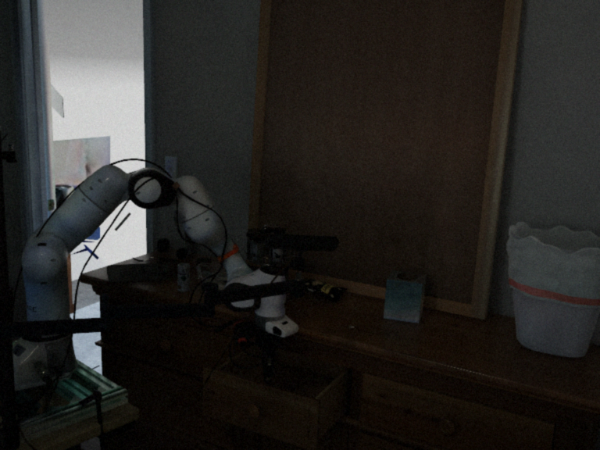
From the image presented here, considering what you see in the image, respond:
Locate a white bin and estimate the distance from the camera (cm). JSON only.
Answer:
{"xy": [550, 258], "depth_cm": 170.1}

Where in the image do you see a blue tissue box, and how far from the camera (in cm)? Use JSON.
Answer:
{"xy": [401, 294], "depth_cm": 199.2}

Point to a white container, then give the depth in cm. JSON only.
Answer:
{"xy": [185, 273], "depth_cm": 218.1}

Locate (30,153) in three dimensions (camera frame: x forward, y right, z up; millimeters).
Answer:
(3119, -1314, 349)

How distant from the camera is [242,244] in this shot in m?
2.597

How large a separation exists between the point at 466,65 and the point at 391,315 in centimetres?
81.2

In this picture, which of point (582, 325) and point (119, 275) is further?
point (119, 275)

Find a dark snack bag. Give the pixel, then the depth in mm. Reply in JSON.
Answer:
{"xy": [331, 294], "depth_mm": 2173}

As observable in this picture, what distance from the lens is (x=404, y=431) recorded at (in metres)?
1.848

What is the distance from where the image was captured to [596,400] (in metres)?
1.536

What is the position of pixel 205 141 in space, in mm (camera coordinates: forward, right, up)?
(2595, -386, 338)

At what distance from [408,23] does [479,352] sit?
1053mm

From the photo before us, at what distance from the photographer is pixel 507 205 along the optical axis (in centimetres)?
205.1

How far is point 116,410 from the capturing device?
5.448ft

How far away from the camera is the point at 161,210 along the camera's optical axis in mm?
2780

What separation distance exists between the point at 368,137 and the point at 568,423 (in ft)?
3.497

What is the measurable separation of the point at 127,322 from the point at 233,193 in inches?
25.66

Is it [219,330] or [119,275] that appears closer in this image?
[219,330]

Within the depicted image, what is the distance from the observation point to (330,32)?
2194mm

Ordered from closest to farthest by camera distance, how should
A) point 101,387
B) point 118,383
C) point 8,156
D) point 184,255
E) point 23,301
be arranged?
point 101,387, point 8,156, point 118,383, point 184,255, point 23,301

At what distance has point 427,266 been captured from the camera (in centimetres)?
210.5
